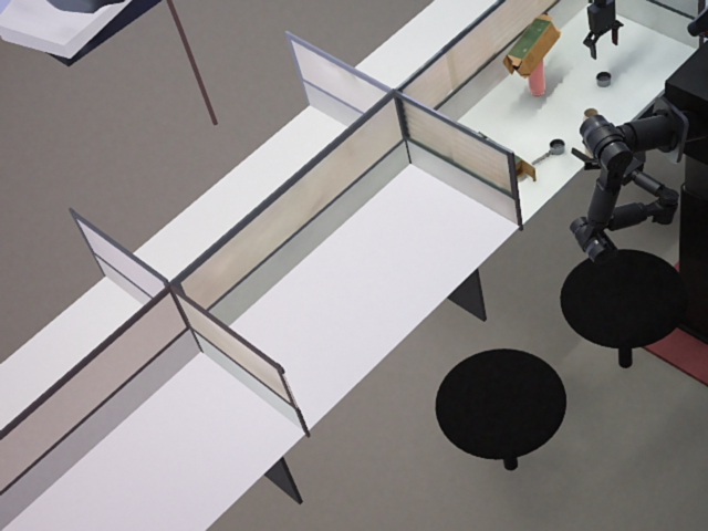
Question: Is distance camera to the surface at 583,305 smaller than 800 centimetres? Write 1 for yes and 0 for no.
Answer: 1

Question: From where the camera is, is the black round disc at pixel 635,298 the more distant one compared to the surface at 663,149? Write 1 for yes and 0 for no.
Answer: 1

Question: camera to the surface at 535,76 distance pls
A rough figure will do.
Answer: From where the picture was taken, the surface at 535,76 is about 446 centimetres away.

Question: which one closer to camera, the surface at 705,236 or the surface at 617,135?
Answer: In the comparison between the surface at 705,236 and the surface at 617,135, the closer to the camera is the surface at 617,135.

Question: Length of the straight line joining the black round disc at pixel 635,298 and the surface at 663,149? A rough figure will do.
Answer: The real-world distance between the black round disc at pixel 635,298 and the surface at 663,149 is approximately 74 centimetres.

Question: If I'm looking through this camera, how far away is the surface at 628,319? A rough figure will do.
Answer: From the lens, the surface at 628,319 is about 425 centimetres away.

